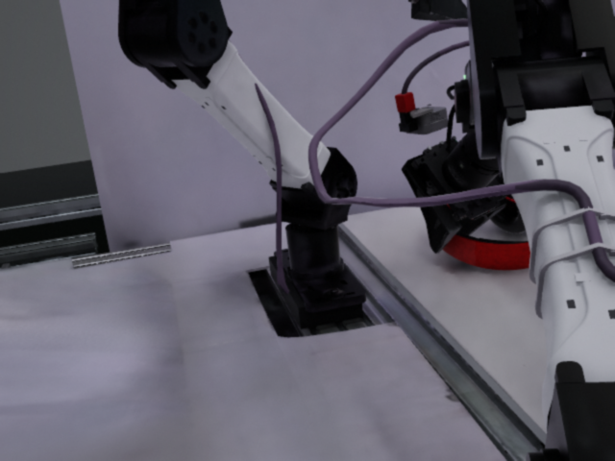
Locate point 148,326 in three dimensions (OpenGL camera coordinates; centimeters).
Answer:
(-18.5, -11.1, -85.1)

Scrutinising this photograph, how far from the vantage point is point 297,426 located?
62.0 cm

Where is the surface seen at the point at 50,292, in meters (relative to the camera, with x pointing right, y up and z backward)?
(-0.349, -0.084, -0.991)

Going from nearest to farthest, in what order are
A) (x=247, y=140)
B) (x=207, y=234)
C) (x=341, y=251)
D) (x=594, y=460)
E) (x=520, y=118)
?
(x=594, y=460) < (x=520, y=118) < (x=247, y=140) < (x=341, y=251) < (x=207, y=234)

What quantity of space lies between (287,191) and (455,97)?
22.7cm

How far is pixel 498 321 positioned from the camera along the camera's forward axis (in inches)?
30.37

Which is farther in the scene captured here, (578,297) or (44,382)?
(44,382)

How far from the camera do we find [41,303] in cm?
95.4

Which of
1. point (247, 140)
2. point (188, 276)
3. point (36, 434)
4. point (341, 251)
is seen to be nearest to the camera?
point (36, 434)

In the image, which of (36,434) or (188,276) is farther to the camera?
(188,276)

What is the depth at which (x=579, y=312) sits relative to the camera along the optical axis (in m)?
0.346

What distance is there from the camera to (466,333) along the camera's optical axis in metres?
0.752

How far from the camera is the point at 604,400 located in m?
0.308

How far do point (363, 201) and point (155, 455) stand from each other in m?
0.318

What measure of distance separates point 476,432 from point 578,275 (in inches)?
10.50

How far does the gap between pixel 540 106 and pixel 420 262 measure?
1.670ft

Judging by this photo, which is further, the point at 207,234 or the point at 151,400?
the point at 207,234

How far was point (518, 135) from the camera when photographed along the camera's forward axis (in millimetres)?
437

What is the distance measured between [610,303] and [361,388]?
35.4 centimetres

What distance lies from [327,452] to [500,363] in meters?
0.204

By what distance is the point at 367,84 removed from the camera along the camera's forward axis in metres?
0.546

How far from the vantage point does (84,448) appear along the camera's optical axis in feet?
2.043

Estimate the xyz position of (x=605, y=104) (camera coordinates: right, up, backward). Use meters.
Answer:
(0.178, 0.076, -0.437)
